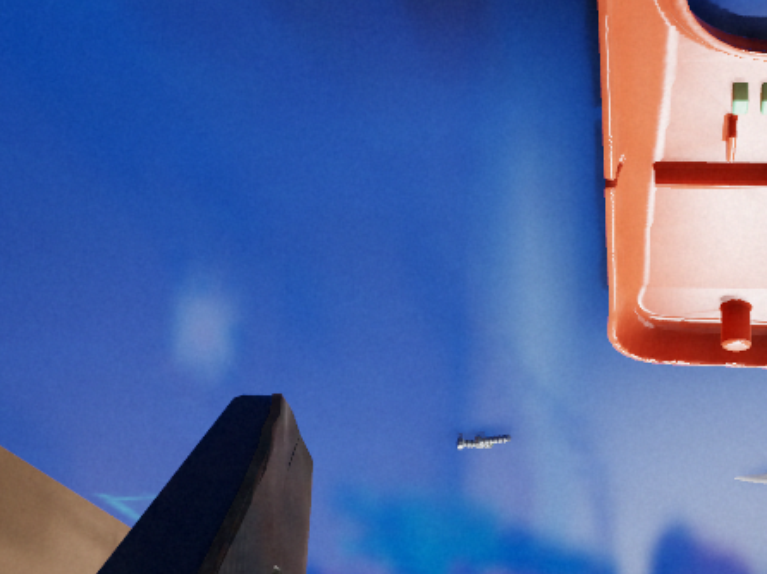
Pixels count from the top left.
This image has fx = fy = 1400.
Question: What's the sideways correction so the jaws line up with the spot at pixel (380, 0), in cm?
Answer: left by 3.1

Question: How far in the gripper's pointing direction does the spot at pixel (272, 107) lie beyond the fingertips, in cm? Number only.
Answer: 6.2

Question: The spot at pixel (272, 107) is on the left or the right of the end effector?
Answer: left

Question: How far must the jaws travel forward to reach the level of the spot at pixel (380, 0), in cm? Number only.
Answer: 5.3

